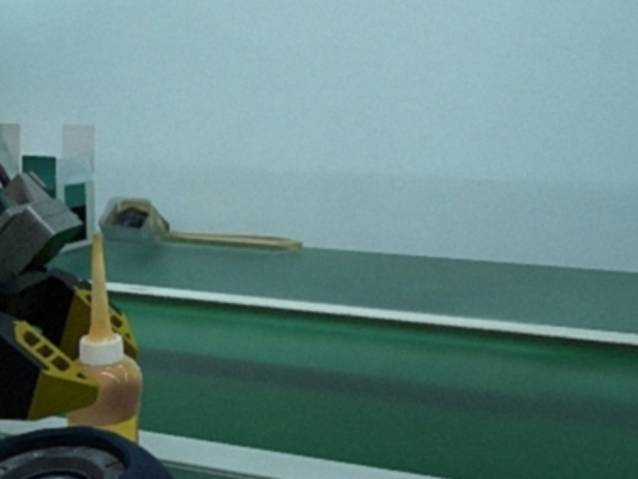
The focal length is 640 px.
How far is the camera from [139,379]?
0.42 m

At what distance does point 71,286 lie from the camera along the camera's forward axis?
17.71 inches

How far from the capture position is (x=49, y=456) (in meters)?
0.29

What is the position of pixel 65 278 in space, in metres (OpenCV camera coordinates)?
(-0.182, 0.029, 0.452)

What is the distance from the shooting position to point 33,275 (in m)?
0.44

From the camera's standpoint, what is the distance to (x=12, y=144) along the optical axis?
120.9cm

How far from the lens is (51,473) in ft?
0.93

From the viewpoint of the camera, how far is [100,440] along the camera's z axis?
29.8 centimetres

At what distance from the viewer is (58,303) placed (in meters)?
0.45

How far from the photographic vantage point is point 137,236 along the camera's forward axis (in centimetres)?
134.9
